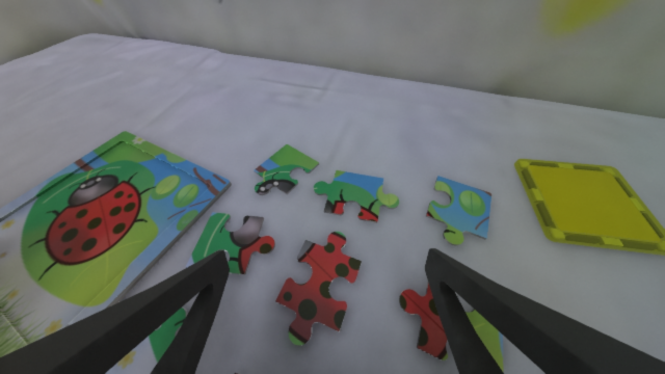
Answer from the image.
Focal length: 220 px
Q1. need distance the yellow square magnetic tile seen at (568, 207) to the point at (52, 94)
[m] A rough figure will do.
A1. Looks like 0.57 m.

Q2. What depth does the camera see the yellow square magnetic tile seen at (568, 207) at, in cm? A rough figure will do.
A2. About 16 cm from the camera.

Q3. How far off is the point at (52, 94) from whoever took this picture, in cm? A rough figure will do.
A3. Roughly 28 cm.

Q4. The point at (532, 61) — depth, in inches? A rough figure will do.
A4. Approximately 9 in.

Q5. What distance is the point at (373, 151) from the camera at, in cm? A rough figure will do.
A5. It's roughly 20 cm from the lens.

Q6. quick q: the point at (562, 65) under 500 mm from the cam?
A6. yes

